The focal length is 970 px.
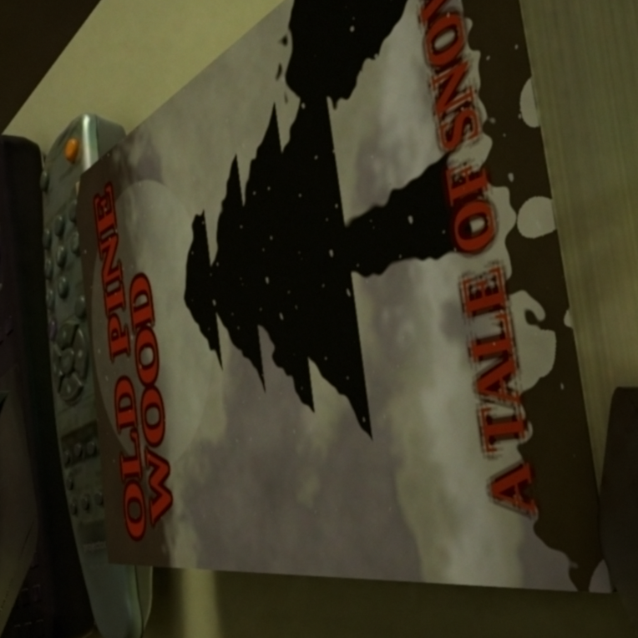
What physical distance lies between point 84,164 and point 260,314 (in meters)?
0.138

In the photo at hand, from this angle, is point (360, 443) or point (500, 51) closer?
point (500, 51)

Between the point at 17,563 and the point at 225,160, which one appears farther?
the point at 225,160

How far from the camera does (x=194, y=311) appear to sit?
21.5 cm

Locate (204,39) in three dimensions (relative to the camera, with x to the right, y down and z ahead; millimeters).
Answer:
(-33, -80, 279)

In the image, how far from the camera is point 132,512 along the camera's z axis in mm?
246

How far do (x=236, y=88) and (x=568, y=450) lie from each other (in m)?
0.106

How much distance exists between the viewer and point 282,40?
0.595 ft

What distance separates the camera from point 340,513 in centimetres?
17.0

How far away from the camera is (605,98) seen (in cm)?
14.0

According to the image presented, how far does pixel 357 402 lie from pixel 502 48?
63 millimetres

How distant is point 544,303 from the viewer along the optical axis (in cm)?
13.0

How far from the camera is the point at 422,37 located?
14.9 centimetres

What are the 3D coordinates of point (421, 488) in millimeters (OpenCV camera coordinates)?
(16, 27, 152)

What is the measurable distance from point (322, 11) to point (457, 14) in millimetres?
35

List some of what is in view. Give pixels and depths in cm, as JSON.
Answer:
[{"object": "book", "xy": [280, 232], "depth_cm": 18.5}]

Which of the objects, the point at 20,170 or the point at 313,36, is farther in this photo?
the point at 20,170

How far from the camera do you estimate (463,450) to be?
0.472 feet
